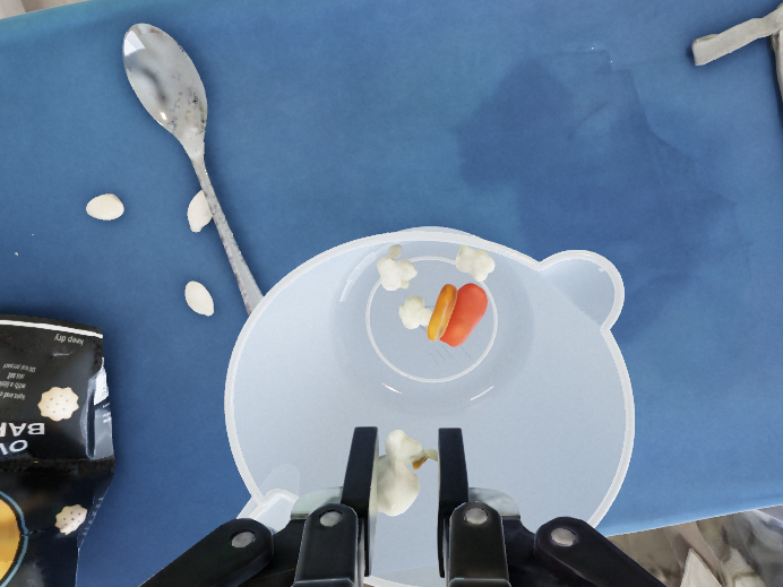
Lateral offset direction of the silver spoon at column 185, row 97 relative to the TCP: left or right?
Left
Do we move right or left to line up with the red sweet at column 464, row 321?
Right
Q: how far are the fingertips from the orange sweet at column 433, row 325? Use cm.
11.4 centimetres
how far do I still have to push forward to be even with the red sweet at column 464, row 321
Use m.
0.122 metres
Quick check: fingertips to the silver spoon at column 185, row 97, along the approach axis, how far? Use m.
0.137 metres
